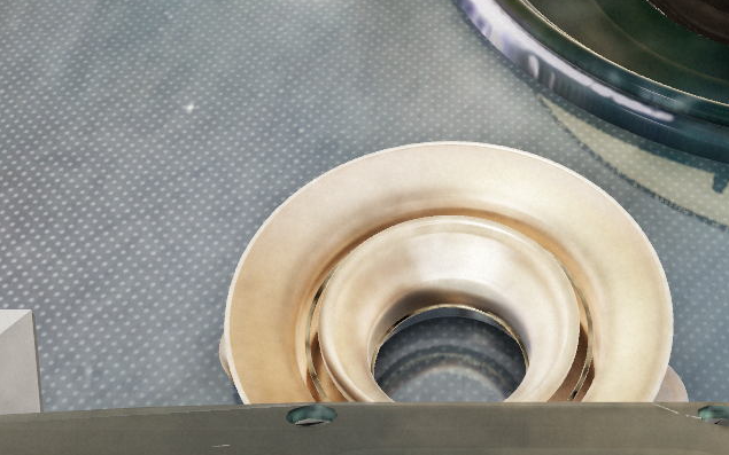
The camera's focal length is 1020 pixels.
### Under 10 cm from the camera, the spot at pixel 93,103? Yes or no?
No

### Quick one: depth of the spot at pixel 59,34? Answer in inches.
11.4 in

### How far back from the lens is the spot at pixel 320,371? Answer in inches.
8.1 in

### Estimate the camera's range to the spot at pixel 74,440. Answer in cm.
5.8 cm

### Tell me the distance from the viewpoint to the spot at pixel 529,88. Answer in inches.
10.6 in

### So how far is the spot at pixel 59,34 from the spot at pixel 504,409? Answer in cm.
25.6 cm

